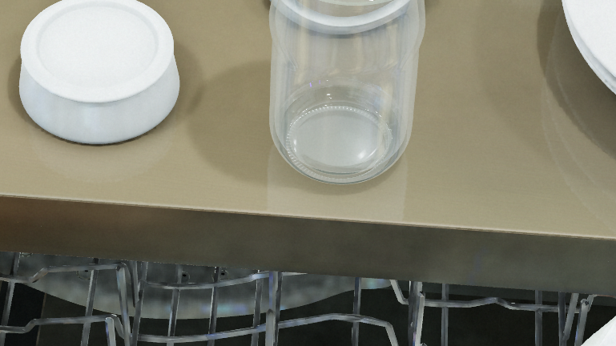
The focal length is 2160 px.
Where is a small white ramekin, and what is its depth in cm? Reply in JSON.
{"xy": [129, 78], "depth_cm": 96.0}
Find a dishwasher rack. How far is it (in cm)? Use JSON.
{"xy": [113, 293], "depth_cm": 136.4}
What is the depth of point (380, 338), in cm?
188.1
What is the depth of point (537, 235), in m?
0.94
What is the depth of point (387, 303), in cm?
190.5
